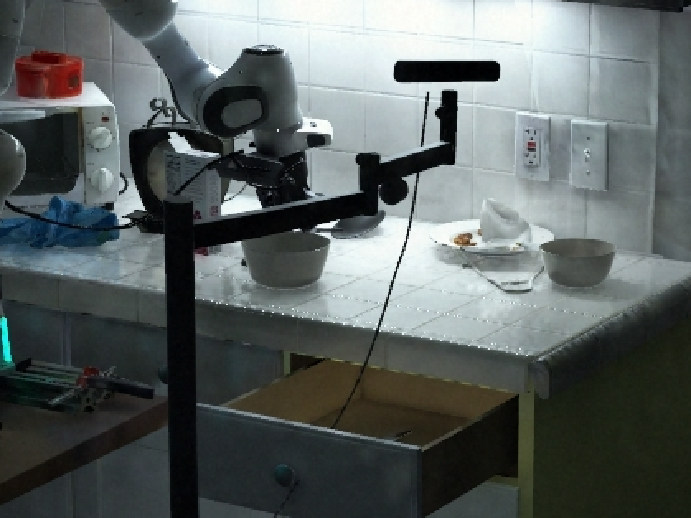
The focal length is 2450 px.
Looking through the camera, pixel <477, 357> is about 3.59 metres away.
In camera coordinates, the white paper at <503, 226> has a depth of 4.05 metres.
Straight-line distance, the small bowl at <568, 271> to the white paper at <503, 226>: 0.20 metres.
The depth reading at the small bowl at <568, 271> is 3.89 metres.
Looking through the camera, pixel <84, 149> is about 4.38 metres away.
